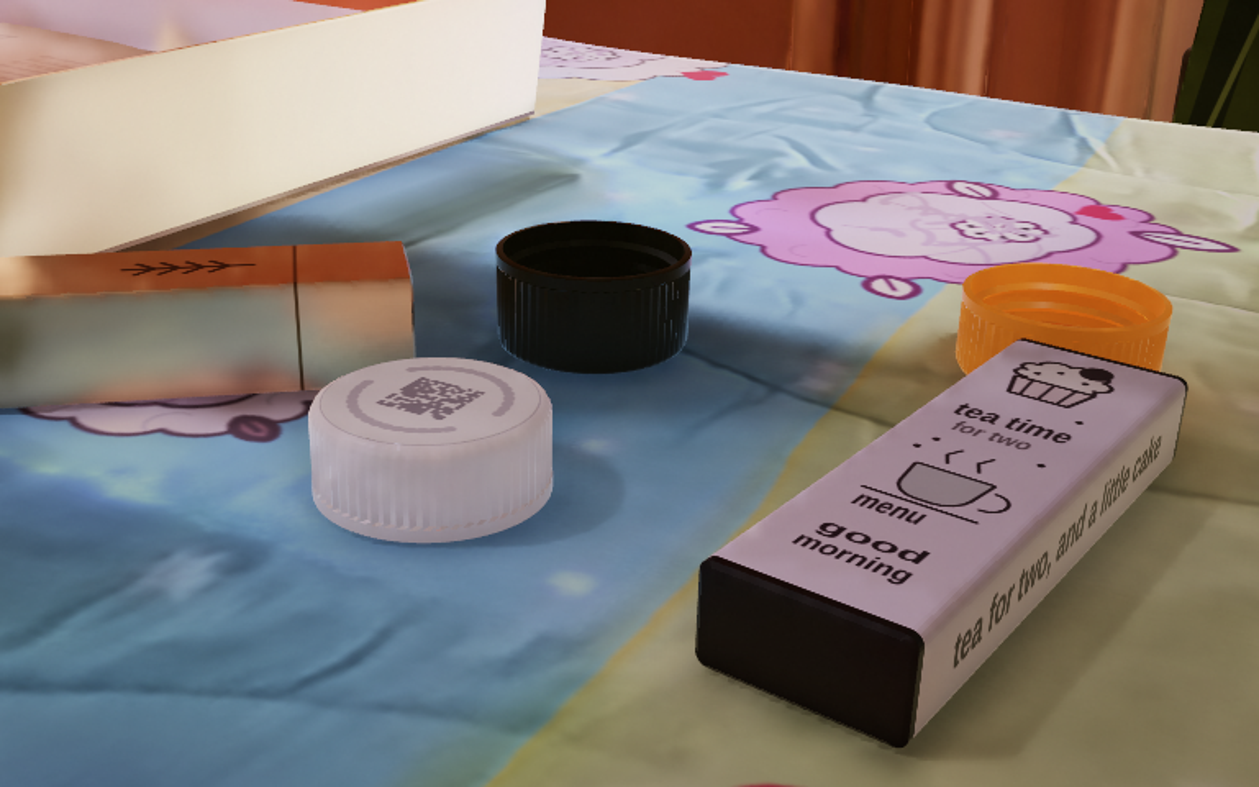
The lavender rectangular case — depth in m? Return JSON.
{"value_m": 0.138}
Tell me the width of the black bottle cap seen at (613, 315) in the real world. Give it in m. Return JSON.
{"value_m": 0.029}
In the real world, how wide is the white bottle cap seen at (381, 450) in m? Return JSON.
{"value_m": 0.029}
